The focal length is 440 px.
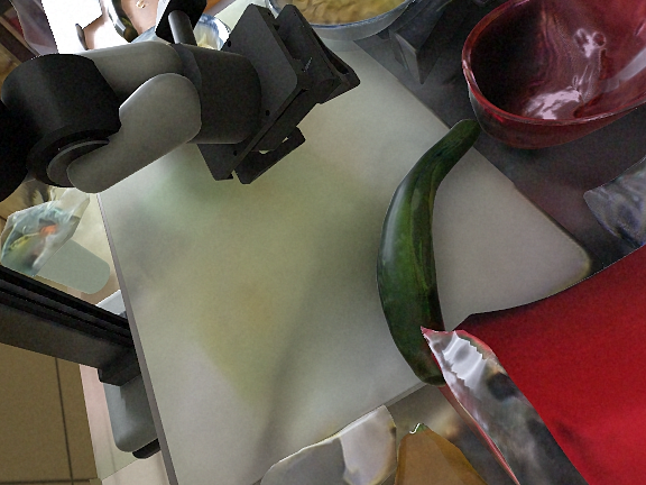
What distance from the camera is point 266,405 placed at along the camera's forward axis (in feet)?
1.383

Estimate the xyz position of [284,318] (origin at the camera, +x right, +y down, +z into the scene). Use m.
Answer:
(-0.040, 0.078, 0.455)

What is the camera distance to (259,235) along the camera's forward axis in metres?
0.508

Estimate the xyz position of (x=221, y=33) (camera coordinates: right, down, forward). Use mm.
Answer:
(-139, -285, 596)

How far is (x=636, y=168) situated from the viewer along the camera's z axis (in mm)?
398

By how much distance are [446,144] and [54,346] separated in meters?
0.948

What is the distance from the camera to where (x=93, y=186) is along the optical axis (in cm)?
22.2

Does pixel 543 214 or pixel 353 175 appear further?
pixel 353 175

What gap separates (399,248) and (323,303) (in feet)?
0.322

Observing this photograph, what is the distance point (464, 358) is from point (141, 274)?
39.2 cm

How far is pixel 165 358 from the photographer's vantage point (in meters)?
0.474

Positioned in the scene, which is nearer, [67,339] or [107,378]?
[67,339]

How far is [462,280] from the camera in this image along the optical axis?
0.421 metres

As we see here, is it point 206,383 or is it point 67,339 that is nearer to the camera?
point 206,383

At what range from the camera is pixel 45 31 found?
5.311 feet

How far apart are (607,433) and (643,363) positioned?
0.058 meters

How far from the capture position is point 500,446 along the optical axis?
266 millimetres
